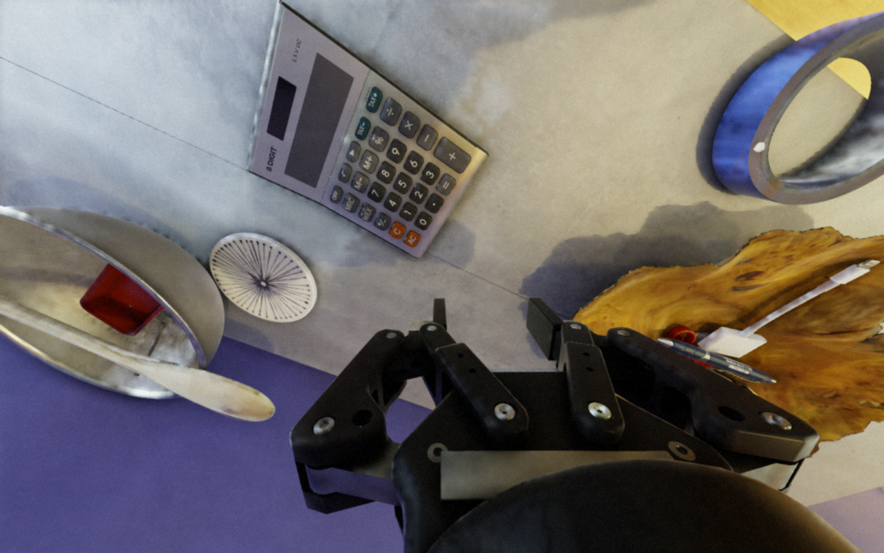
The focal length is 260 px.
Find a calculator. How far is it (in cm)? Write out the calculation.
Position in the image: (406, 173)
Edge pixels: (303, 196), (385, 75)
Size in the image = √((385 − 303)² + (196 − 75)²) = 146 px
Physical size ≈ 10.3 cm
Depth = focal length × physical size / size in the image = 260 × 10.3 / 146 = 18.3 cm
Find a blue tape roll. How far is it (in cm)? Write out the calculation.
Position in the image: (853, 157)
Edge pixels: (798, 40), (798, 205)
Size in the image = 205 − 40 = 165 px
Physical size ≈ 9.4 cm
Depth = focal length × physical size / size in the image = 260 × 9.4 / 165 = 14.8 cm
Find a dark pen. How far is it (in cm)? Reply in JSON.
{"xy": [719, 359], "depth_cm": 22.5}
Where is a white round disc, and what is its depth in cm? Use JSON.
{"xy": [273, 279], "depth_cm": 25.6}
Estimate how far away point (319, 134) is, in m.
0.175
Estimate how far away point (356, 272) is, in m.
0.253
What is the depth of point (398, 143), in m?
0.177
